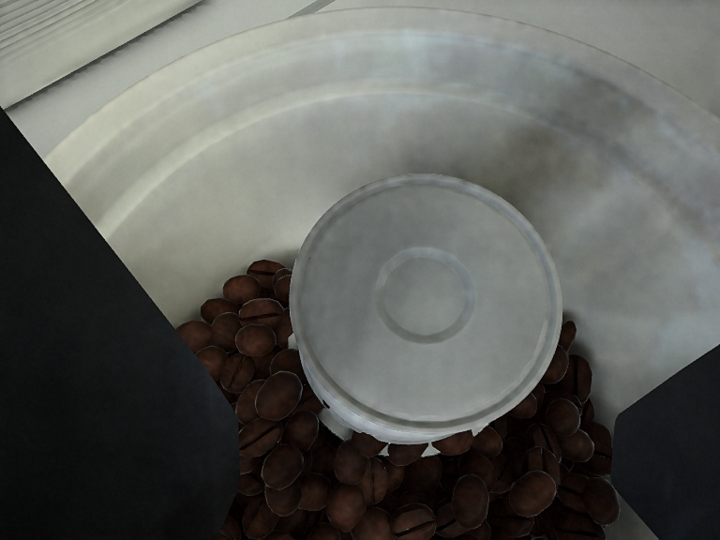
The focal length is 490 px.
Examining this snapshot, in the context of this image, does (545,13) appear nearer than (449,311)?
No

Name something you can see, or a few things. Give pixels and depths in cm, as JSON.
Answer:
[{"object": "small white plastic cup", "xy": [402, 285], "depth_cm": 6.8}]

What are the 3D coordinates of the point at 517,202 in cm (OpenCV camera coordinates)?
(3.8, -1.6, 11.9)

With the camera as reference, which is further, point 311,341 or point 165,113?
point 165,113

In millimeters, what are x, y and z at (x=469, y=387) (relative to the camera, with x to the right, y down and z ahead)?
(14, 15, 63)

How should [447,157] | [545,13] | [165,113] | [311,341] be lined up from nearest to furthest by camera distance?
[311,341], [165,113], [447,157], [545,13]

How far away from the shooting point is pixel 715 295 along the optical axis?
94mm

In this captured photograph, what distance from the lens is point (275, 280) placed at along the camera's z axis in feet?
0.39

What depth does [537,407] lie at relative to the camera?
0.11 meters

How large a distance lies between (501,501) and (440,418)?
56mm

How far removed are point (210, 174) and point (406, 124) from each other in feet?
0.15

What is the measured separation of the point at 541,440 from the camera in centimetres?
10.6

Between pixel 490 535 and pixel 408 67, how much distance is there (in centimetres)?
9.9

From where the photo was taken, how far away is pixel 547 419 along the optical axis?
10.8cm

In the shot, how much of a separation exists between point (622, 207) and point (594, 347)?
1.42 inches

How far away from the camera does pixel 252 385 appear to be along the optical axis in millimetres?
103

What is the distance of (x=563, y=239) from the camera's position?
0.384 feet

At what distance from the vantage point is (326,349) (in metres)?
0.07
